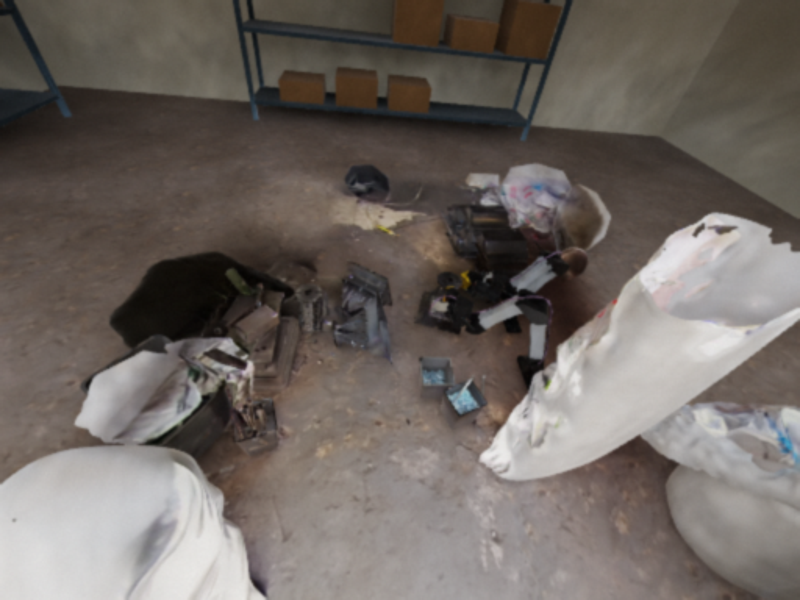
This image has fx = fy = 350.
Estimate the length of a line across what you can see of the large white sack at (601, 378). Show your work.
True size ≈ 98.9 cm
Edges: (486, 467), (779, 243)
Apparent size = √((779 − 486)² + (467 − 243)²) = 369 px
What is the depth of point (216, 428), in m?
1.17
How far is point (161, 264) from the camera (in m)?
1.48
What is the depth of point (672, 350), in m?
0.62
